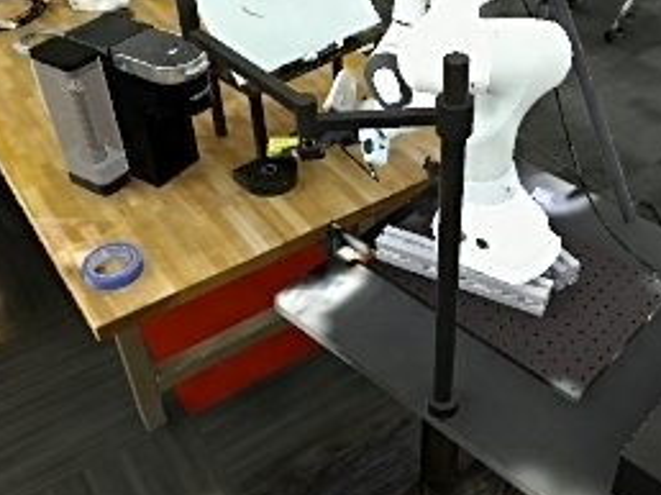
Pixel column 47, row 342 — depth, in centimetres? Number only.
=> 245
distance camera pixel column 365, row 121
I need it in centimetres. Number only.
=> 84
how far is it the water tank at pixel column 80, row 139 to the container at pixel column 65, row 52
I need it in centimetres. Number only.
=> 17
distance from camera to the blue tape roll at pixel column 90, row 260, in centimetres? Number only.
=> 154
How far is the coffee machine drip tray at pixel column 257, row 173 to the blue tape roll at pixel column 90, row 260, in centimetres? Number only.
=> 37
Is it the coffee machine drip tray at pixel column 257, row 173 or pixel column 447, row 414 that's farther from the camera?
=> coffee machine drip tray at pixel column 257, row 173
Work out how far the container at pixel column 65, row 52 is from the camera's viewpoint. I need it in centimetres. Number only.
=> 155
